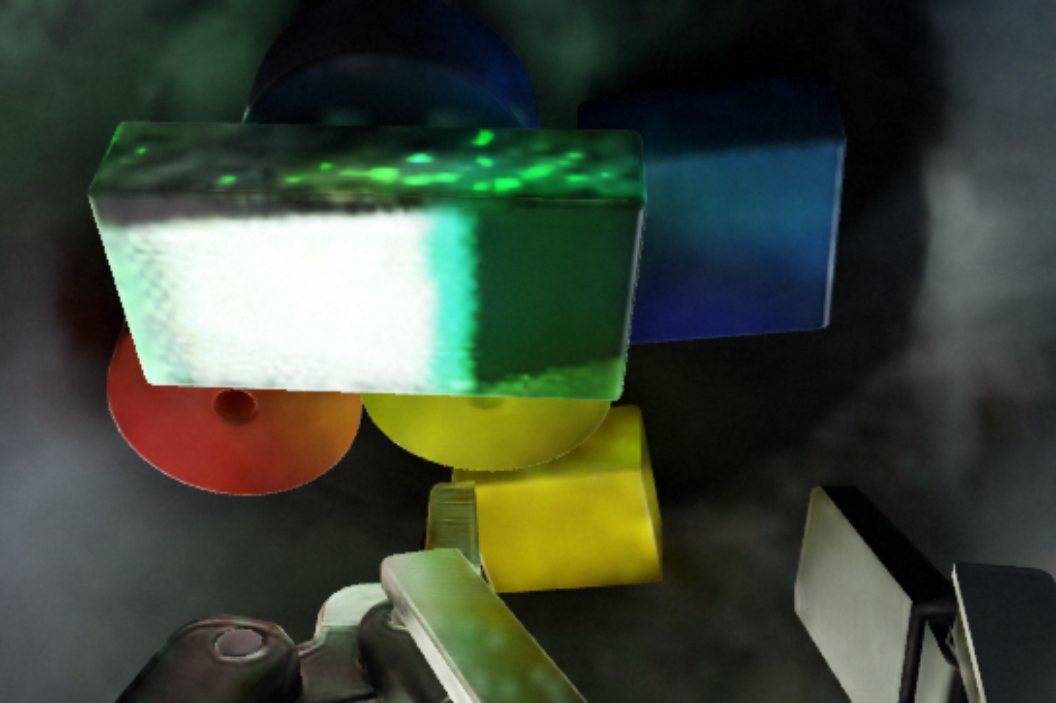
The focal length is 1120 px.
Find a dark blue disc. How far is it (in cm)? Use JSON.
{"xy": [324, 78], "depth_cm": 12.3}
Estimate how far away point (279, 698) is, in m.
0.114
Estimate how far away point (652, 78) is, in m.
0.135
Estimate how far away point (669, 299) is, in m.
0.144
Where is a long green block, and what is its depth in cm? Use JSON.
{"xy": [555, 256], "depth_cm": 12.2}
